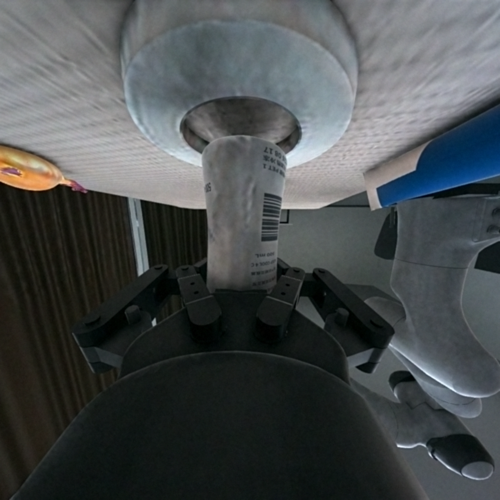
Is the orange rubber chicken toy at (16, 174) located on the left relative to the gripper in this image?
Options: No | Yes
Yes

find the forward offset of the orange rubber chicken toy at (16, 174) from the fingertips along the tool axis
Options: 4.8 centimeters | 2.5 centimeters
2.5 centimeters

